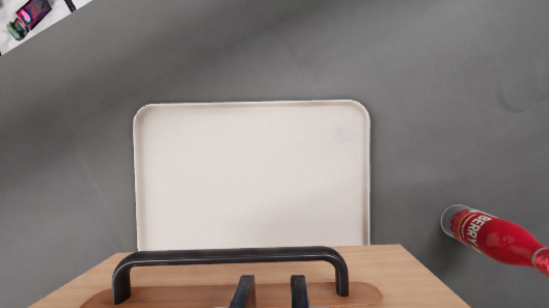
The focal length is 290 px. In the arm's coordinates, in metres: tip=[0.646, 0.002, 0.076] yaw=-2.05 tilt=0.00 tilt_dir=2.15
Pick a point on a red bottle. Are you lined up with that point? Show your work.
Red bottle: pixel (478, 226)
Spot straight below the gripper: (277, 257)
Offset right in the picture: about 0.254 m
Offset up in the picture: about -0.040 m, ignoring height (the point only appears above the landing spot because of the viewpoint)
Picture right, in the arm's axes = (cos(yaw), sin(yaw)) = (cos(-2.05), sin(-2.05)) = (-0.461, -0.887)
Picture up, in the arm's axes = (-sin(yaw), cos(yaw)) = (0.887, -0.461)
Move = offset right * picture right + offset up * picture up = 0.254 * (-0.461, -0.887) + (-0.040) * (0.887, -0.461) = (-0.153, -0.207) m
Target = tip + move = (0.646, 0.002) + (-0.153, -0.207) = (0.493, -0.205) m
Length of the move = sqrt((-0.153)^2 + (-0.207)^2) = 0.257 m
Lined up (within 0.02 m)? 0.257 >= 0.02, so no
